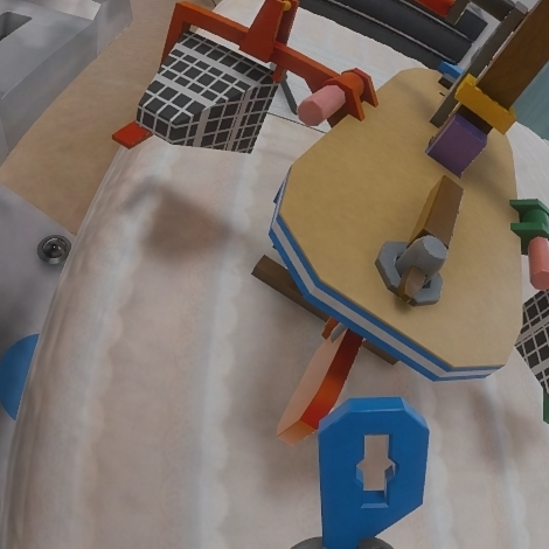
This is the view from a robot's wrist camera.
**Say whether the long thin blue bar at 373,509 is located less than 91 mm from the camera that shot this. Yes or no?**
Yes

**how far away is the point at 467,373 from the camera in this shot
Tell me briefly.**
It's about 127 mm away.

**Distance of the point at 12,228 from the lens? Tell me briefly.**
The depth is 413 mm.

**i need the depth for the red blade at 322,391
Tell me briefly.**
Estimated at 142 mm.

